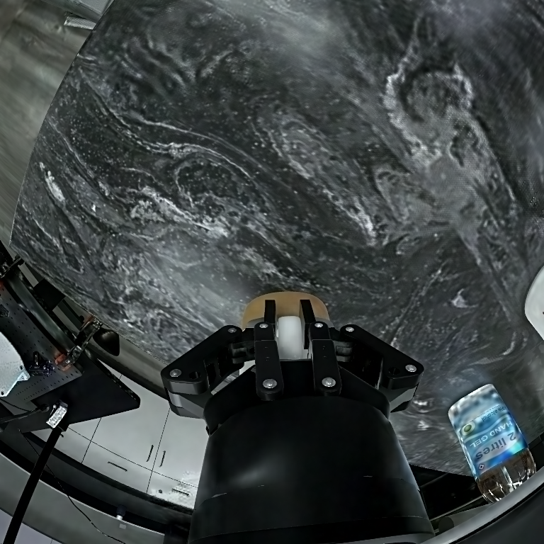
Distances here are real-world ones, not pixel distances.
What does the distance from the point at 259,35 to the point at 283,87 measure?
0.05 metres

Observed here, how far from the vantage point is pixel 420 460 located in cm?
53.4

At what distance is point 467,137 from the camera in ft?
0.69

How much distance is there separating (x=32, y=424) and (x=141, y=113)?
1.16 m

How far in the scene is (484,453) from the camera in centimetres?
29.6

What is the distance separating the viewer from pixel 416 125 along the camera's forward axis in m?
0.21

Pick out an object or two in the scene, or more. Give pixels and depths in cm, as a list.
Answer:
- pump bottle (497, 457): 27.3 cm

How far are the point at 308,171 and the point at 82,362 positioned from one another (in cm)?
54.5

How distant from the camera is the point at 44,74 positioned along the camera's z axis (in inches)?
33.55

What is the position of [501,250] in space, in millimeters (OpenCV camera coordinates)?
(283, -27, 267)

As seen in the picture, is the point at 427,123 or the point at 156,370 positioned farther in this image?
the point at 156,370

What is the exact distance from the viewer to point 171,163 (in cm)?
23.2

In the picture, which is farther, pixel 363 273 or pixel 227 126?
pixel 363 273

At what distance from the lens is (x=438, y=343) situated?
0.33 metres

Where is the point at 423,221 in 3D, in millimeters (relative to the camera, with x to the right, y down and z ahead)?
(154, -51, 255)

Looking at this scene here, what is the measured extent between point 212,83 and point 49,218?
0.24 metres

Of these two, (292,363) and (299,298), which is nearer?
(292,363)

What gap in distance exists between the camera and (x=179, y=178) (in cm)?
23.9
